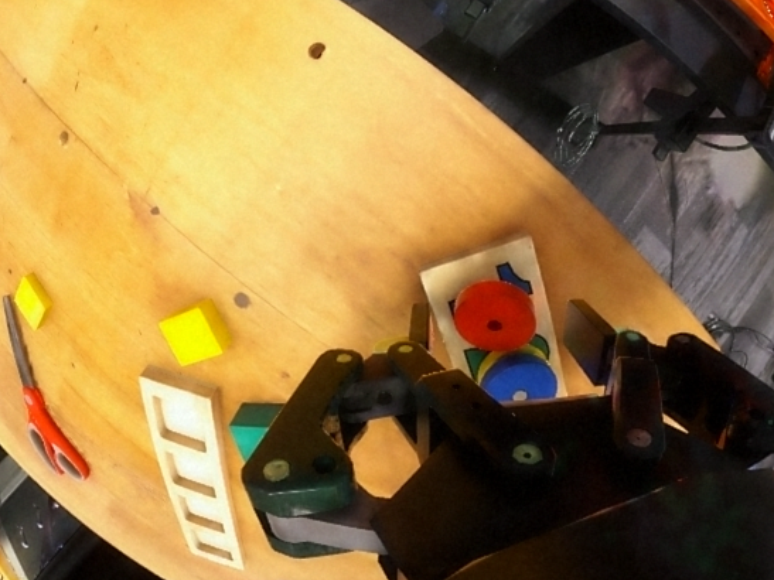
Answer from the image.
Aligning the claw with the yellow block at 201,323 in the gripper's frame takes 14.6 centimetres to the left and 1.2 centimetres down.
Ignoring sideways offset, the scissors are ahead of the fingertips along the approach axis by 1.0 centimetres.
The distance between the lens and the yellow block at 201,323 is 18.1 centimetres.
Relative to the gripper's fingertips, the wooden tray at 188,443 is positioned 18.7 centimetres to the left, 10.8 centimetres down and 1.4 centimetres forward.
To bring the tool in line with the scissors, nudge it left.
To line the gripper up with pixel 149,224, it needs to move 18.2 centimetres to the left.
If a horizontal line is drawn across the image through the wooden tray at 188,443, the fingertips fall above it.
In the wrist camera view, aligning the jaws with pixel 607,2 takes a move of 10.2 centimetres to the right and 18.5 centimetres up.
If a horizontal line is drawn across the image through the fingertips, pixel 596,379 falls below it.
